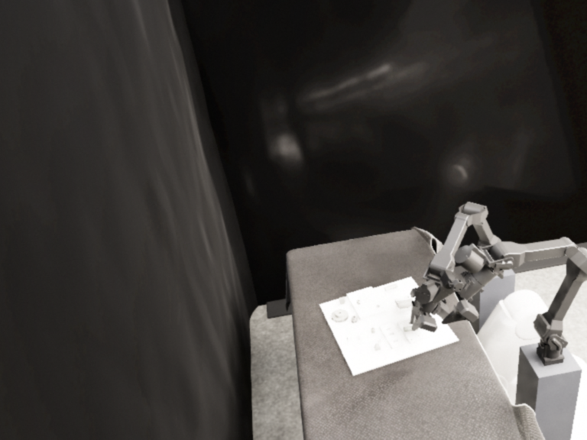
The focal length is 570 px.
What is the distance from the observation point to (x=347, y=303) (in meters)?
2.140

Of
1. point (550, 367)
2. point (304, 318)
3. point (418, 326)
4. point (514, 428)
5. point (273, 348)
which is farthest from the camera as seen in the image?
point (273, 348)

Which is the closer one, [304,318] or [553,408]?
[553,408]

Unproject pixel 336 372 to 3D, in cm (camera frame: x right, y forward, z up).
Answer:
(14.4, 186.8, -50.5)

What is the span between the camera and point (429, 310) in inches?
73.63

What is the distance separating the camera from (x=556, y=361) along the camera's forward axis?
1.741 meters

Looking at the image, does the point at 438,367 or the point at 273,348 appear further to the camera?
the point at 273,348

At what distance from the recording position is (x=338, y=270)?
2.333 m

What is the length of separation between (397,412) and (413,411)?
0.166ft

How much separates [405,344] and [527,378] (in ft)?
1.335

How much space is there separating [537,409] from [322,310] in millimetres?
808

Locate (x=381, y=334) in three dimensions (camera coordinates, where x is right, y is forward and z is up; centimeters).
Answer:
(30.8, 197.1, -40.4)

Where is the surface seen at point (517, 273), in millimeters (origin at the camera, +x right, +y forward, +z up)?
(1349, 3328, -325)

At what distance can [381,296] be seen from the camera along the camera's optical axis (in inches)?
84.50

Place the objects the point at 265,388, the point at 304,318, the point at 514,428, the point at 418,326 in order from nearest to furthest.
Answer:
the point at 514,428, the point at 418,326, the point at 304,318, the point at 265,388

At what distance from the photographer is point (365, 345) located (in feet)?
6.363

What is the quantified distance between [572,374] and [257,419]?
1538mm

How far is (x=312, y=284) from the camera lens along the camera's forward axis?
89.84 inches

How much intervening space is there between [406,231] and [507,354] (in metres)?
0.695

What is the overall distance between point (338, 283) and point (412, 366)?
20.76 inches

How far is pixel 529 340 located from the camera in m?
2.008

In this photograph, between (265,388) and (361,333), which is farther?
(265,388)

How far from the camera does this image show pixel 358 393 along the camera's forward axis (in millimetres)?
1780
